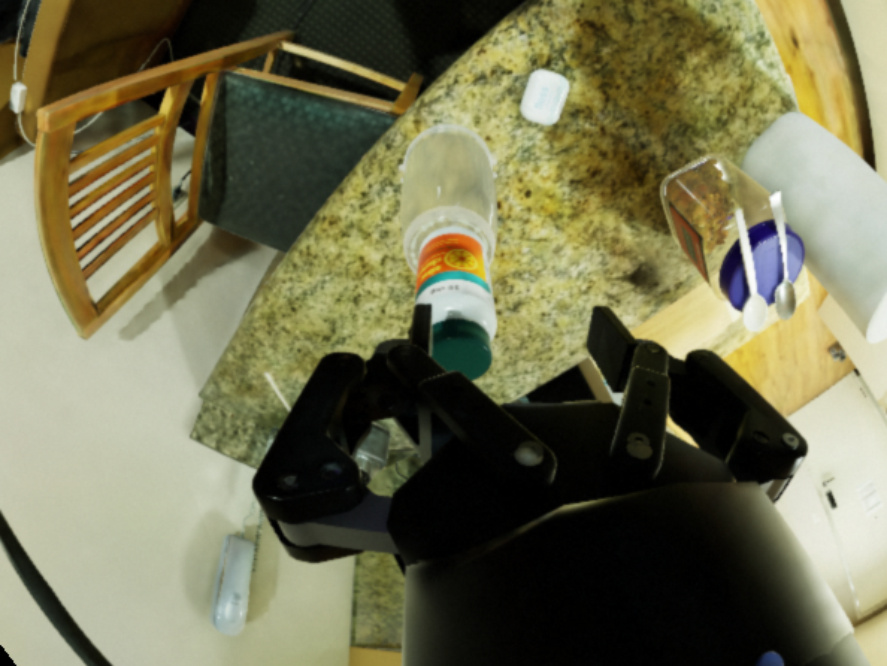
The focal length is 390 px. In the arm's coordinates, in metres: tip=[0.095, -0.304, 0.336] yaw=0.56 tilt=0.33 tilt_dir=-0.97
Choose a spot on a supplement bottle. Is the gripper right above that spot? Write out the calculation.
Supplement bottle: at (453, 284)
Spot straight below the gripper: (471, 127)
Error right in the image ≈ -0.024 m
Error up in the image ≈ -0.020 m
Image right, in the arm's axes = (cos(yaw), sin(yaw)) = (cos(0.56), sin(0.56)) = (0.847, 0.531)
Image up, in the arm's axes = (-sin(yaw), cos(yaw)) = (-0.531, 0.847)
Move = error right × image right + error up × image up = -0.024 × (0.847, 0.531) + (-0.020) × (-0.531, 0.847) = (-0.010, -0.030) m
New position = tip + move = (0.095, -0.304) + (-0.010, -0.030) = (0.085, -0.334) m
Length of the move = √((-0.010)² + (-0.030)²) = 0.032 m
Lined up (within 0.02 m)? 0.032 ≥ 0.02, so no
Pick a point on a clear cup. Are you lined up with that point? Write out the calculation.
Clear cup: at (454, 194)
Spot straight below the gripper: (471, 127)
Error right in the image ≈ -0.022 m
Error up in the image ≈ -0.007 m
Image right, in the arm's axes = (cos(yaw), sin(yaw)) = (cos(0.56), sin(0.56)) = (0.847, 0.531)
Image up, in the arm's axes = (-sin(yaw), cos(yaw)) = (-0.531, 0.847)
Move = error right × image right + error up × image up = -0.022 × (0.847, 0.531) + (-0.007) × (-0.531, 0.847) = (-0.015, -0.018) m
New position = tip + move = (0.095, -0.304) + (-0.015, -0.018) = (0.080, -0.322) m
Length of the move = √((-0.015)² + (-0.018)²) = 0.023 m
Lined up (within 0.02 m)? 0.023 ≥ 0.02, so no
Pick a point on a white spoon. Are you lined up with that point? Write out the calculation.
White spoon: at (753, 303)
Spot straight below the gripper: (471, 127)
Error right in the image ≈ 0.317 m
Error up in the image ≈ -0.103 m
Image right, in the arm's axes = (cos(yaw), sin(yaw)) = (cos(0.56), sin(0.56)) = (0.847, 0.531)
Image up, in the arm's axes = (-sin(yaw), cos(yaw)) = (-0.531, 0.847)
Move = error right × image right + error up × image up = 0.317 × (0.847, 0.531) + (-0.103) × (-0.531, 0.847) = (0.323, 0.081) m
New position = tip + move = (0.095, -0.304) + (0.323, 0.081) = (0.418, -0.223) m
Length of the move = √(0.323² + 0.081²) = 0.333 m
Lined up (within 0.02 m)? 0.333 ≥ 0.02, so no
